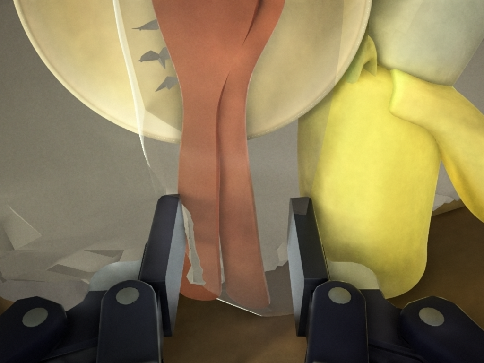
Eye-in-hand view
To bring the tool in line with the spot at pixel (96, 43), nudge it left.
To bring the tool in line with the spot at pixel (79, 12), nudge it left.
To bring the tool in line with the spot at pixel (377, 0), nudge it right.
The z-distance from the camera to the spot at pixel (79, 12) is 129 mm.
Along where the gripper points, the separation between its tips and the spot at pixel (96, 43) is 14 mm.
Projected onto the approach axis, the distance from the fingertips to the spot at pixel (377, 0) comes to 9 mm.
